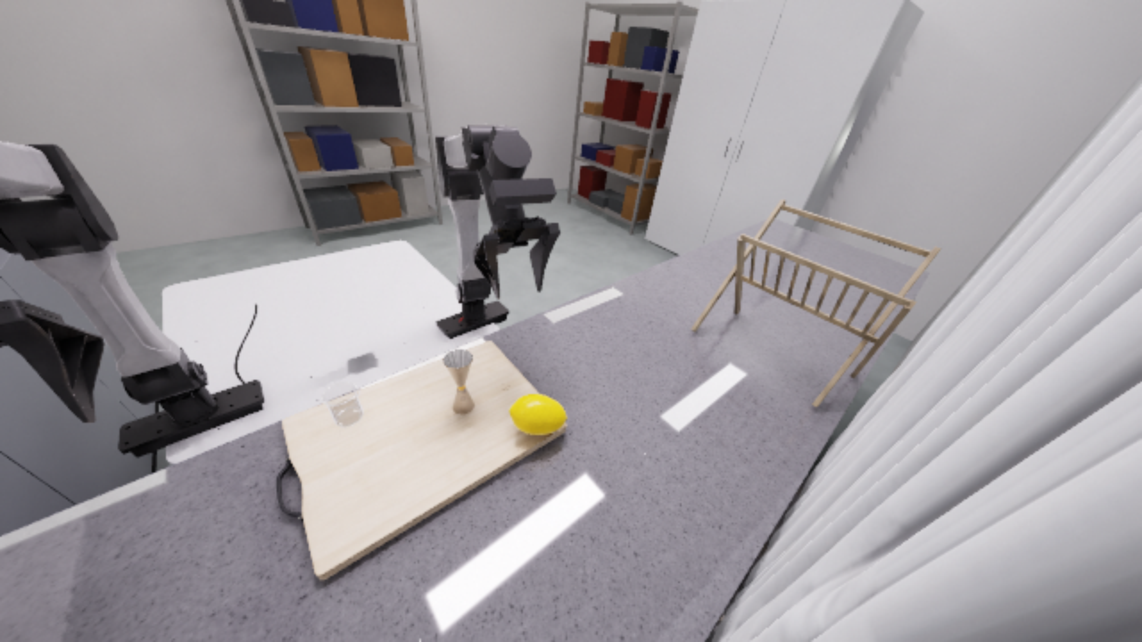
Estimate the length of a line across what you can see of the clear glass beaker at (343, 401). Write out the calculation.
True size ≈ 7.3 cm
Edges: (333, 383), (356, 423)
Size in the image = √((356 - 333)² + (423 - 383)²) = 46 px
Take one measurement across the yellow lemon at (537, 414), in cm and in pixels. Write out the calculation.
True size ≈ 8.9 cm
Edges: (510, 414), (565, 414)
Size in the image = 565 - 510 = 55 px
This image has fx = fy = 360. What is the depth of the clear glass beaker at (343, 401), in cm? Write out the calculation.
Distance = focal length × true size / size in the image = 360 × 7.3 / 46 = 57.1 cm
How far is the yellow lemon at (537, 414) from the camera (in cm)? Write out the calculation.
Distance = focal length × true size / size in the image = 360 × 8.9 / 55 = 58.3 cm
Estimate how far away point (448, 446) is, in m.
0.569
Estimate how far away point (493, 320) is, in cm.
103.6
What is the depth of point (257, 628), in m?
0.391
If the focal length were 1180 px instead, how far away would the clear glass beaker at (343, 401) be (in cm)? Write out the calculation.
Distance = focal length × true size / size in the image = 1180 × 7.3 / 46 = 187.3 cm
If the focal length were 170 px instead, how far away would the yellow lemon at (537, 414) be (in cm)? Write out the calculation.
Distance = focal length × true size / size in the image = 170 × 8.9 / 55 = 27.5 cm
